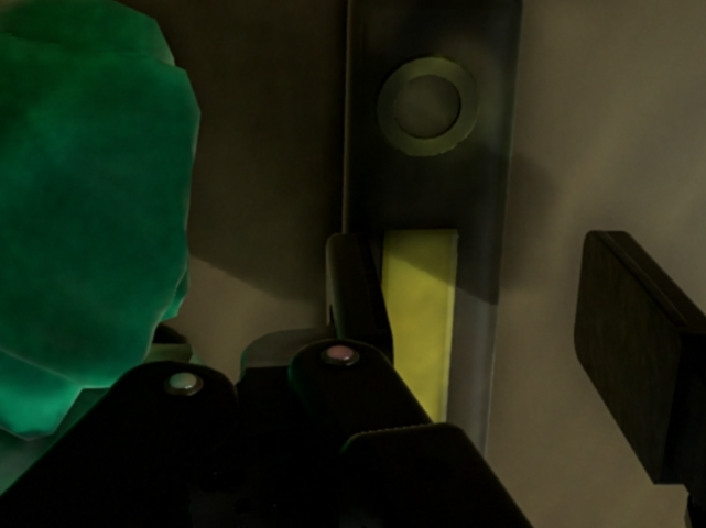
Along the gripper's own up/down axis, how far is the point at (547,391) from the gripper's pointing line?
1.0 inches down

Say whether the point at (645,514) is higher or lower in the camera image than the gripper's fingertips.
Lower

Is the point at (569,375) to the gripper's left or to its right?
Right

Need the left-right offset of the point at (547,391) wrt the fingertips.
0.7 inches to the right

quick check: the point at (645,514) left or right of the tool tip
Right

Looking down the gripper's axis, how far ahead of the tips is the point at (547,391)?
0.4 inches

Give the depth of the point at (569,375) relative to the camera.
7.3 inches

